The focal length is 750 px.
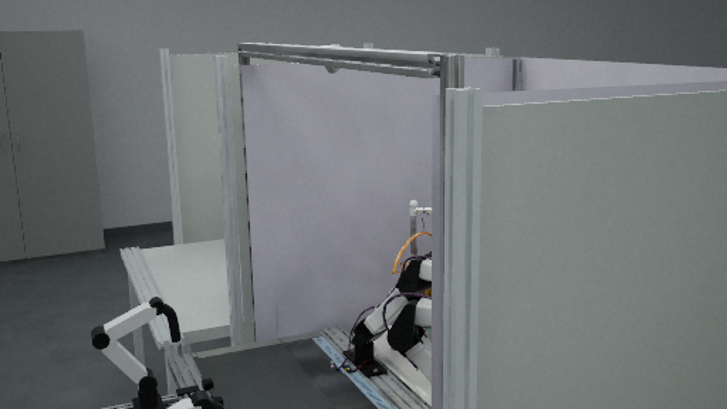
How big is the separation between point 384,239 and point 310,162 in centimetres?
40.6

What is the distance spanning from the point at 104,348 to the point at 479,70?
1.57m

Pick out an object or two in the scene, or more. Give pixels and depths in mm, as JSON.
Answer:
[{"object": "clothes rack", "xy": [425, 210], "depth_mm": 2521}]

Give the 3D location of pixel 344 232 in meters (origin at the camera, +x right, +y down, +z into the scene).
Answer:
(-0.067, 0.096, 2.610)

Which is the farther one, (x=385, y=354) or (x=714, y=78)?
(x=385, y=354)

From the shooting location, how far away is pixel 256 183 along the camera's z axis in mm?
2439

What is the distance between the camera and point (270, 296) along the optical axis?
8.350ft

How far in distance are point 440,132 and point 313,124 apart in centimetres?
127.5

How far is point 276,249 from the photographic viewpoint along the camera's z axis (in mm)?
2517

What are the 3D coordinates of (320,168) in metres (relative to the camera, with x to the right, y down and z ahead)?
(-0.145, -0.121, 2.521)

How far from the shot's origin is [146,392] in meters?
2.09

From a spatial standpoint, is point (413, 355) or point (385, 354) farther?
point (385, 354)

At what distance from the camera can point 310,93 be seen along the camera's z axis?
96.48 inches

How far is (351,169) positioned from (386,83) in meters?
0.32

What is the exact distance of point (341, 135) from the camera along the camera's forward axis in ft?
8.30

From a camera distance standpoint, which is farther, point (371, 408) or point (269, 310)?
point (269, 310)

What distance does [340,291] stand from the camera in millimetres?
2652

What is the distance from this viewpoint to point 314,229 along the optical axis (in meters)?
2.56
